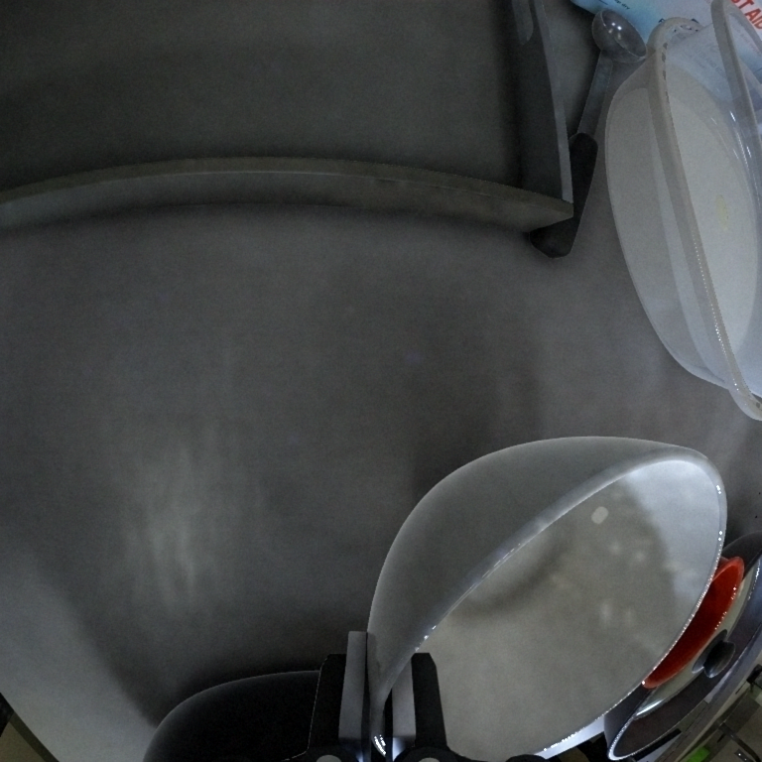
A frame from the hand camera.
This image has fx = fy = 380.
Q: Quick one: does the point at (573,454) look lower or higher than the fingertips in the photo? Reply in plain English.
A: The point at (573,454) is higher in the photo.
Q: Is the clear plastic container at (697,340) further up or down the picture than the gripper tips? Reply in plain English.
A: The clear plastic container at (697,340) is further up in the picture.
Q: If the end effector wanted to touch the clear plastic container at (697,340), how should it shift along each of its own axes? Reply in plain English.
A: The move is 15.9 cm right, 8.8 cm up and 6.9 cm forward.
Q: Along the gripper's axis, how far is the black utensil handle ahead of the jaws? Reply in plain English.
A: Still 7.7 cm.
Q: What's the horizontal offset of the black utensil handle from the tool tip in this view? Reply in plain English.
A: 7.5 cm right, more or less.
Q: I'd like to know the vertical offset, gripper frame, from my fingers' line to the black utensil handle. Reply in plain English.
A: You need 12.8 cm up.
